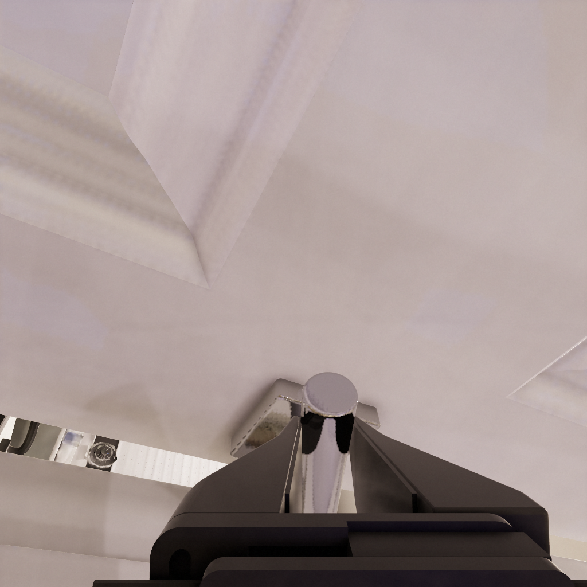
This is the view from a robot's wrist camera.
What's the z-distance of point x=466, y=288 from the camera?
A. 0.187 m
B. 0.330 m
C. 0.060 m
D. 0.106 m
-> A
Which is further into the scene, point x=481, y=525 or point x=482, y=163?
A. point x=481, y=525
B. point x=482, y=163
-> B
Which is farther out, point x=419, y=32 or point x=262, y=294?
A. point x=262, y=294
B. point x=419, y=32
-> A
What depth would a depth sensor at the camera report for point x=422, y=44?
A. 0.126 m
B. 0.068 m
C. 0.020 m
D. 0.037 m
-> A
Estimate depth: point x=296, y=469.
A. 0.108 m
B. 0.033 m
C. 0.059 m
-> A
